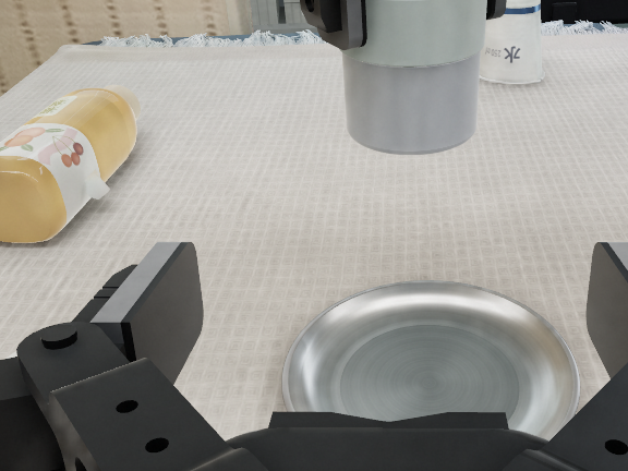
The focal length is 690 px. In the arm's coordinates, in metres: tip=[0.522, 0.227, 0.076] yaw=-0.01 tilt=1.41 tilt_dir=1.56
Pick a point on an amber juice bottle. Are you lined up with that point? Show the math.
Amber juice bottle: pixel (69, 162)
Going straight down, the gripper lands: below the image
Offset right in the image ≈ -0.221 m
Offset up in the image ≈ 0.282 m
Image right, in the arm's axes = (cos(yaw), sin(yaw)) = (cos(-0.01), sin(-0.01)) = (1.000, -0.010)
Image up, in the arm's axes = (-sin(yaw), cos(yaw)) = (0.010, 1.000)
Move = offset right × image right + offset up × image up = -0.221 × (1.000, -0.010) + 0.282 × (0.010, 1.000) = (-0.218, 0.284) m
Target = tip + move = (0.522, 0.227) + (-0.218, 0.284) = (0.304, 0.511) m
Length of the move = √((-0.218)² + 0.284²) = 0.358 m
Lined up (within 0.02 m)? 0.358 ≥ 0.02, so no
